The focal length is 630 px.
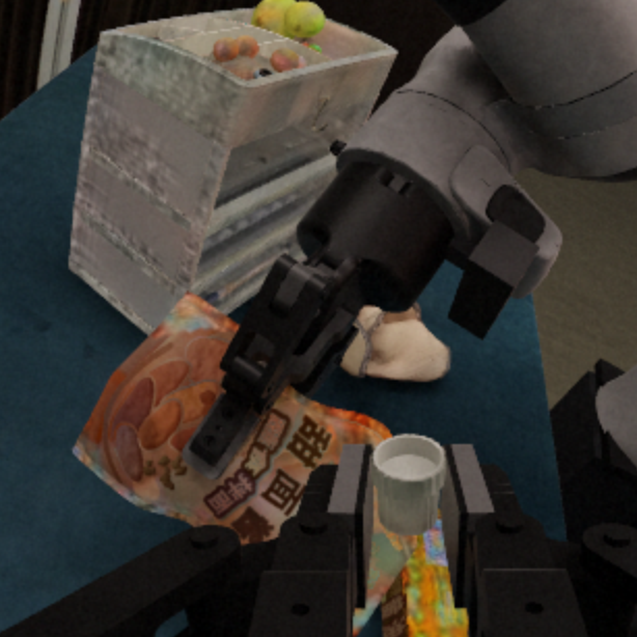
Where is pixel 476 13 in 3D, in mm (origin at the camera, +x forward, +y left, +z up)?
(246, -64, 133)

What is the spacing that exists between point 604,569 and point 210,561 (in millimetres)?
63

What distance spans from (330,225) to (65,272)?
33.7cm

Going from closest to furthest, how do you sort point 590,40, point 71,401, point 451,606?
point 590,40 → point 451,606 → point 71,401

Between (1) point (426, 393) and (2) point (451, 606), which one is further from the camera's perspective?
(1) point (426, 393)

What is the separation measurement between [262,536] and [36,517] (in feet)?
0.643

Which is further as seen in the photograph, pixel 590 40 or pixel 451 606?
pixel 451 606

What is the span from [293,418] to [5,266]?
1.194 feet

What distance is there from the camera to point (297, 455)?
0.292 metres

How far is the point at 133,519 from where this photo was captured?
411 millimetres

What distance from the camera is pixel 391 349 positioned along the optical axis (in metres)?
0.571

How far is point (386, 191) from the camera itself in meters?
0.305

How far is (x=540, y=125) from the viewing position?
0.288 meters

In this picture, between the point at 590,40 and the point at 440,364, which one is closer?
the point at 590,40

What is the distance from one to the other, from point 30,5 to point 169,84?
2.695ft

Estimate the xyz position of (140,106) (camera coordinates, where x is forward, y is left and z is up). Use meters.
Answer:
(0.415, 0.126, 0.148)

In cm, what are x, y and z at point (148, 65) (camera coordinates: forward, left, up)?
(39.2, 11.6, 16.9)

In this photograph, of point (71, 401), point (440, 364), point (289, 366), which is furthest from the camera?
point (440, 364)

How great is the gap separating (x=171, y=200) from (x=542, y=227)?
0.856 ft

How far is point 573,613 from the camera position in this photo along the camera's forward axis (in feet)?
0.223

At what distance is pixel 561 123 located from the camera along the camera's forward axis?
0.274 m

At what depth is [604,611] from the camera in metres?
0.089

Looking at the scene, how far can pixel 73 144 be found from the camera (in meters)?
0.680
